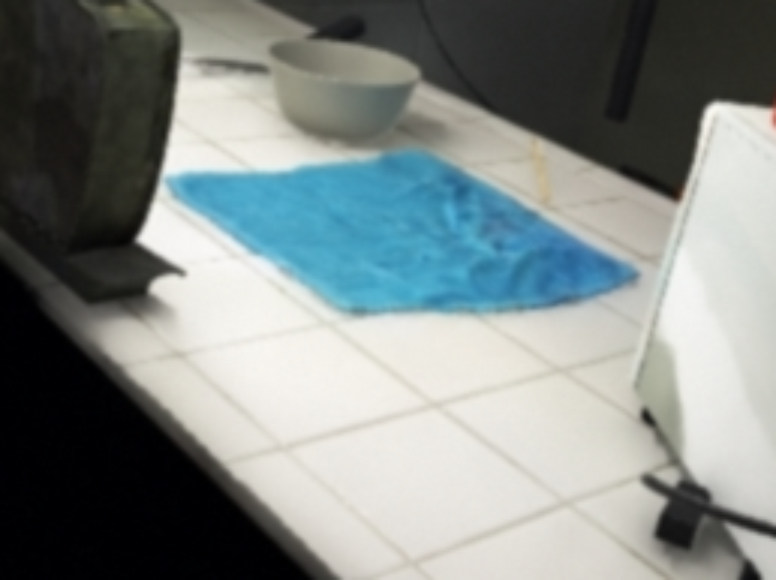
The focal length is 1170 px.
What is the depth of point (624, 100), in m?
1.867
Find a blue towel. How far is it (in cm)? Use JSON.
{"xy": [341, 217], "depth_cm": 92.8}
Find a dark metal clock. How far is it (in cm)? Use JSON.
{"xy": [82, 40], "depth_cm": 66.7}
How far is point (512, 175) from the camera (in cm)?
111.1
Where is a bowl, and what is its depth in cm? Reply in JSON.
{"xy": [314, 79], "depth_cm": 105.6}
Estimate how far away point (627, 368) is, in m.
0.790
